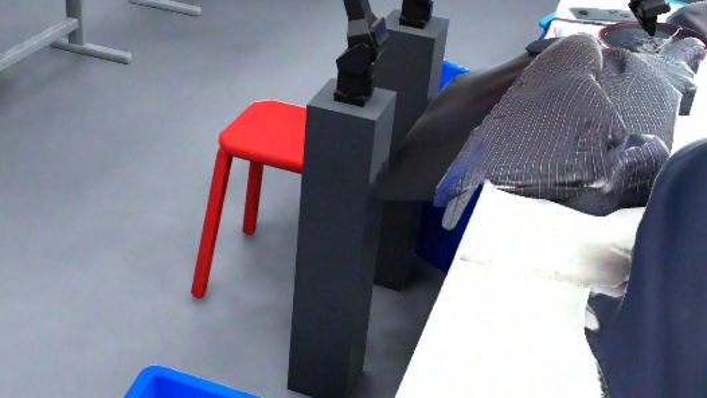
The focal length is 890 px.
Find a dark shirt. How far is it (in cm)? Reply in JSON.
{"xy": [500, 131], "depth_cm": 159.1}
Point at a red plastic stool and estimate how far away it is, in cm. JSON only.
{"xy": [276, 143], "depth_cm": 213.7}
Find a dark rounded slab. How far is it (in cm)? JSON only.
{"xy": [605, 18], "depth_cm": 221.8}
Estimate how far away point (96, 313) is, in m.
2.248
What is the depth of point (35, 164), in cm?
286.2
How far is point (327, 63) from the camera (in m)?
3.713
